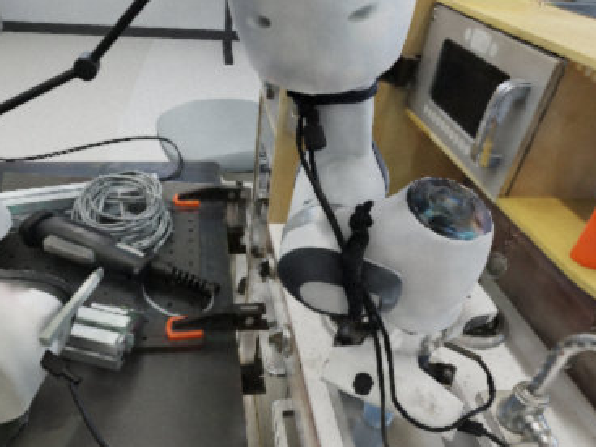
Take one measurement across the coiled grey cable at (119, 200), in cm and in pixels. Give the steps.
Real span ≈ 12.2 cm
Opposite edges: (86, 184), (166, 222)
Apparent span = √((166 - 86)² + (222 - 184)²) = 89 px
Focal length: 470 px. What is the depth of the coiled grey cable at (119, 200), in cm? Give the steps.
Depth = focal length · real span / apparent span = 470 · 12.2 / 89 = 64.4 cm
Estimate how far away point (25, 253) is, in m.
0.605
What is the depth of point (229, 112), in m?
1.638
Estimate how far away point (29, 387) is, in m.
0.326
